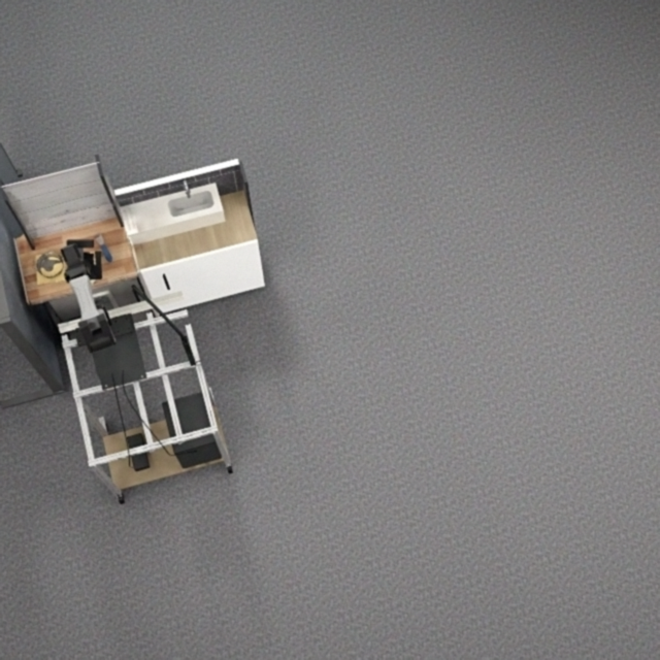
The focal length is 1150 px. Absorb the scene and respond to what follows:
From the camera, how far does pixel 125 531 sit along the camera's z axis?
451.7 centimetres

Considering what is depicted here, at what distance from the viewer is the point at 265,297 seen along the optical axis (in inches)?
190.76

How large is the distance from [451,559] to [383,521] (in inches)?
11.84

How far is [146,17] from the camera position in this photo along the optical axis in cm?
531.4

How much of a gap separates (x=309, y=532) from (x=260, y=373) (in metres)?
0.683

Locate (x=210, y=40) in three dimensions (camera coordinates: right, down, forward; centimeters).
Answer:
(-54.4, -132.1, 527.0)

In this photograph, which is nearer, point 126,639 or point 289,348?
point 126,639

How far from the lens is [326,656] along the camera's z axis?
435.5cm

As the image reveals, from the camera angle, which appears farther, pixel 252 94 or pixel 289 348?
pixel 252 94

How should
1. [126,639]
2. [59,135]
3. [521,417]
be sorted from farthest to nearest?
[59,135] > [521,417] > [126,639]

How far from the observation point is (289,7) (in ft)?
17.478

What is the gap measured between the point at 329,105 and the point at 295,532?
6.264 feet

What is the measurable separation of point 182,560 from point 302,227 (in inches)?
58.61

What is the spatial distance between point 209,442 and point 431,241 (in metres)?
1.352

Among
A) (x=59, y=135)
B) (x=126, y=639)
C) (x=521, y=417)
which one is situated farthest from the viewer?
(x=59, y=135)

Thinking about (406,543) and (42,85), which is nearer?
(406,543)

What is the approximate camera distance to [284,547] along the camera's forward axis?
4.494 meters

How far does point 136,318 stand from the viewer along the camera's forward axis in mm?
4660

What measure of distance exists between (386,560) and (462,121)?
77.48 inches

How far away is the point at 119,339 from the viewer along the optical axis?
4.140 metres

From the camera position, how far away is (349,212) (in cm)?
497.5

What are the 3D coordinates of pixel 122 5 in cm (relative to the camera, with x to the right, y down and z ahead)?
(-96.1, -150.0, 533.6)

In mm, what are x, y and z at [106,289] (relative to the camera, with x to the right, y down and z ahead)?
(-836, -153, 4322)
